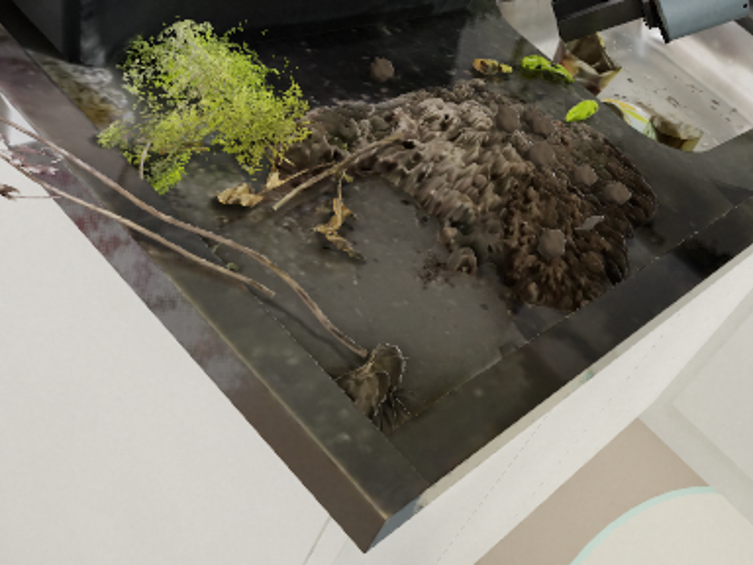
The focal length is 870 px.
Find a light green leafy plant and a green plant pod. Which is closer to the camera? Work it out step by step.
Light green leafy plant: pixel (216, 50), depth ≈ 70.0 cm
Green plant pod: pixel (540, 65), depth ≈ 96.2 cm
Comparison: 70.0 < 96.2
Answer: light green leafy plant
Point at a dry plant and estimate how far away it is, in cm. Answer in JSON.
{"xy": [202, 232], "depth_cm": 54.6}
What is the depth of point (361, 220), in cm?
67.4
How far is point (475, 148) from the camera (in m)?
0.730
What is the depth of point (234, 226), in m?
0.614
